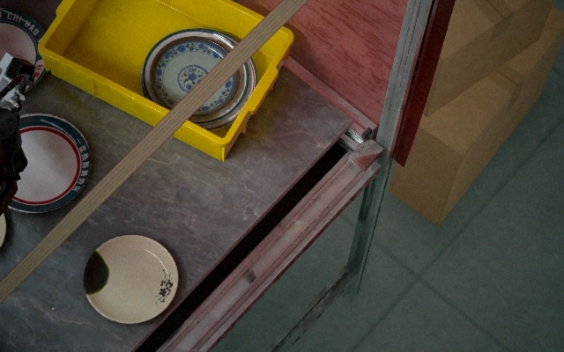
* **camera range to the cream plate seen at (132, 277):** 2.62 m
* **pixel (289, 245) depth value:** 2.71 m
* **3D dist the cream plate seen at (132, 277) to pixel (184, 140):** 0.26 m
